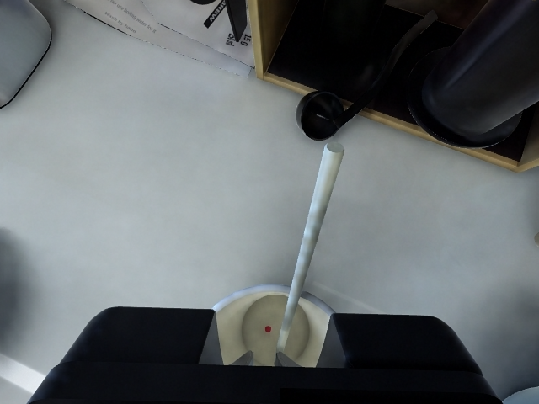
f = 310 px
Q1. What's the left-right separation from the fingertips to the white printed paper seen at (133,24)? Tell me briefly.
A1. 0.136 metres left, roughly.

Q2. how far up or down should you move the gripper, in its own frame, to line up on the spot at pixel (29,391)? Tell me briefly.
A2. It's 0.114 metres down in the gripper's frame.

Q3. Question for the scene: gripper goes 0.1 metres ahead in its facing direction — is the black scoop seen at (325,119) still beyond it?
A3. Yes.

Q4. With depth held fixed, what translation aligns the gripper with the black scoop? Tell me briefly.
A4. Roughly 0.053 metres right and 0.087 metres up.

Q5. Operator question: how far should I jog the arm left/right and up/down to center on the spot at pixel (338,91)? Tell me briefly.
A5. About 0.065 metres right and 0.111 metres up.

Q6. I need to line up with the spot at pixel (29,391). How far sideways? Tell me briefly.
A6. About 0.195 metres left, I think.

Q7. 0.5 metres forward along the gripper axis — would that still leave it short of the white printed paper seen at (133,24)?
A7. No.

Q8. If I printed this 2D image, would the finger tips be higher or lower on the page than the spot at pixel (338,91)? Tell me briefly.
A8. The finger tips are lower in the 2D image.

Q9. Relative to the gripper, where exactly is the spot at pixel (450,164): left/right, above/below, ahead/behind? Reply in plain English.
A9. 0.165 metres right, 0.050 metres up and 0.162 metres forward in the hand's frame.

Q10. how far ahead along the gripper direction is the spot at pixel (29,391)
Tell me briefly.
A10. Roughly 0.062 metres.

